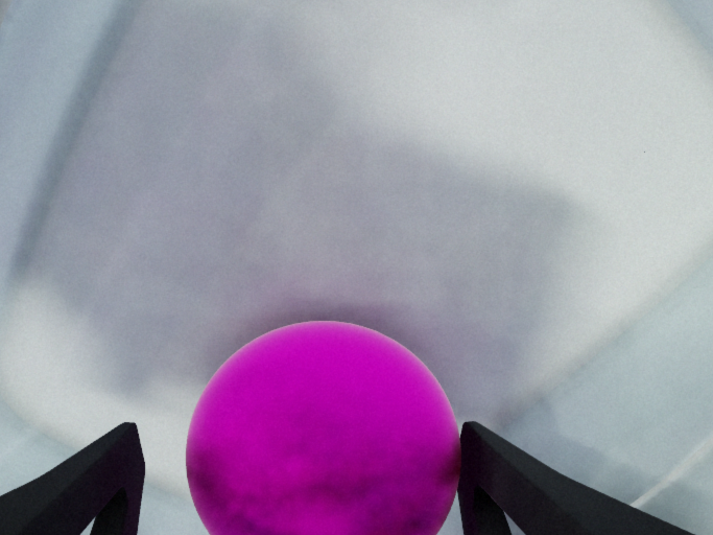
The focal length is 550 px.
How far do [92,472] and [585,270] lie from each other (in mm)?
111

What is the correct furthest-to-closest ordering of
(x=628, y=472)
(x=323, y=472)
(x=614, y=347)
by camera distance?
(x=614, y=347) → (x=628, y=472) → (x=323, y=472)

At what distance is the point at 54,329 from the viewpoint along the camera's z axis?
0.130 m

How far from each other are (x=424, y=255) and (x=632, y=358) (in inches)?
2.27

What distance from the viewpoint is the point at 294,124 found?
103 millimetres

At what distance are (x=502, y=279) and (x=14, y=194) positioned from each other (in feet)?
0.347

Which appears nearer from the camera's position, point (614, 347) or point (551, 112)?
point (551, 112)

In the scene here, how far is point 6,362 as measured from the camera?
0.136 m

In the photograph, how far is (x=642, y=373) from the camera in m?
0.116

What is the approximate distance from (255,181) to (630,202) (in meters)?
0.080

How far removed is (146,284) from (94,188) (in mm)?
27

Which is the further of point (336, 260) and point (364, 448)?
point (336, 260)

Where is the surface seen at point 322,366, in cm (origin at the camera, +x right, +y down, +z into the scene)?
(-0.6, 1.7, 9.4)

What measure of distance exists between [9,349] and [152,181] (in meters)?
0.074

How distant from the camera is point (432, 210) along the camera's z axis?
0.112 meters

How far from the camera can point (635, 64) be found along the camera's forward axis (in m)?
0.094

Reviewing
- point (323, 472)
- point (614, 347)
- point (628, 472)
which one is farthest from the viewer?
point (614, 347)

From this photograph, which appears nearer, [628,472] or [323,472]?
[323,472]

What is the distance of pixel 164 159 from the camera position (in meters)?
0.106

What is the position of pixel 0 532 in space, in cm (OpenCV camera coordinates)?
(-4.6, 3.4, 5.4)

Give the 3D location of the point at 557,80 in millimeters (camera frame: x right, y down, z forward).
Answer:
(39, -36, 97)

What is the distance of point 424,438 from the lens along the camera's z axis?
9.2 cm

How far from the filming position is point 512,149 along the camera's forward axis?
0.105 m
